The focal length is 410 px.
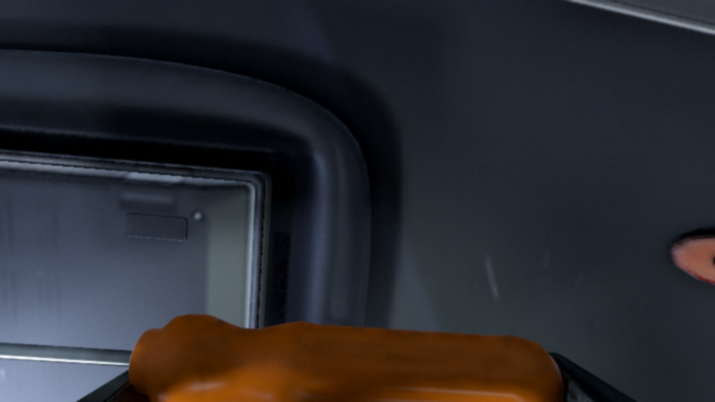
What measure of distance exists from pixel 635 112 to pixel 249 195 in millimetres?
167

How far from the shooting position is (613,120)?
0.583 feet

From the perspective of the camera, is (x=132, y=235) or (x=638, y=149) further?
(x=638, y=149)

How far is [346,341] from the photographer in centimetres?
8.3

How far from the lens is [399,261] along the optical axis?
188 mm

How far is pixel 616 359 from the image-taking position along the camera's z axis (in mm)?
195

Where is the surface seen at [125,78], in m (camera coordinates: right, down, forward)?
(-0.093, -0.049, 0.164)

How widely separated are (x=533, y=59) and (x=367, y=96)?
0.072 metres

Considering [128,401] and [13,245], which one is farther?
[13,245]

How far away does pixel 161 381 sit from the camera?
0.077 m

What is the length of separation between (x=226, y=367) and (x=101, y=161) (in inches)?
4.63

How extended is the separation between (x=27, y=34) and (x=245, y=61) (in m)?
0.093

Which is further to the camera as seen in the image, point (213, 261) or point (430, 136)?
point (430, 136)

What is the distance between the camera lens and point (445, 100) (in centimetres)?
17.7

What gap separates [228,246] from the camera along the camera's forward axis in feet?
0.518

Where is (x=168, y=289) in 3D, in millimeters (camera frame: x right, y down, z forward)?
(-73, 34, 159)

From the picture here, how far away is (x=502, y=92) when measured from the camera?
0.176 m
